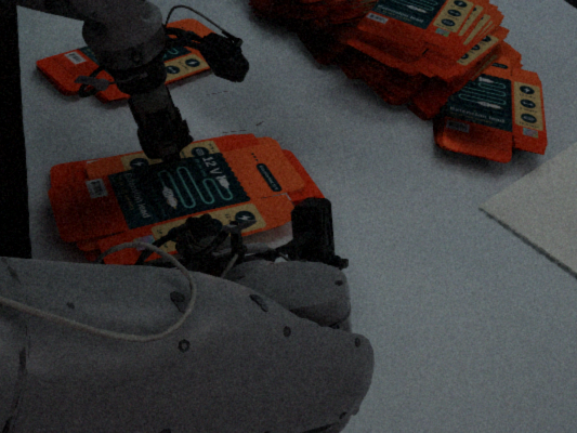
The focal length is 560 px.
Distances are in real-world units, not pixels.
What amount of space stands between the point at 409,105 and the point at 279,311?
709mm

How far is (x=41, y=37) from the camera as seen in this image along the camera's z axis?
36.77 inches

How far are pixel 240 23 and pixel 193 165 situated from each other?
0.458 meters

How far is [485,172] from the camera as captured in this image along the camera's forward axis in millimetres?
817

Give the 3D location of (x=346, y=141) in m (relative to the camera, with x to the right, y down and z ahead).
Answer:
(0.086, -0.111, 0.830)

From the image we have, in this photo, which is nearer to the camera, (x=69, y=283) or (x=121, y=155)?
(x=69, y=283)

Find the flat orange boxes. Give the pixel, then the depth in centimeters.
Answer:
(481, 126), 84.9 centimeters

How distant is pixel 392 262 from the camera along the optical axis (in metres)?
0.665

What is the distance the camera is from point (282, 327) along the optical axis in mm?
278

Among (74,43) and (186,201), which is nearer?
(186,201)

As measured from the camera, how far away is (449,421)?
1.734 feet

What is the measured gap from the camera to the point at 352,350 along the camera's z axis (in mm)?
318

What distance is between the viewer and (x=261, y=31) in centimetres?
104.6

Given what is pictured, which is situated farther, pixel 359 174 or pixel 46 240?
pixel 359 174

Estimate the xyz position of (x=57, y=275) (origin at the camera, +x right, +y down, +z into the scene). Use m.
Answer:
(-0.093, 0.024, 0.225)

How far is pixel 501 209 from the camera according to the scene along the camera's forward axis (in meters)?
0.756

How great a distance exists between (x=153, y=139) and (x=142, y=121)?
0.036m

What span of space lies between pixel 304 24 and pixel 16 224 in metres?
0.718
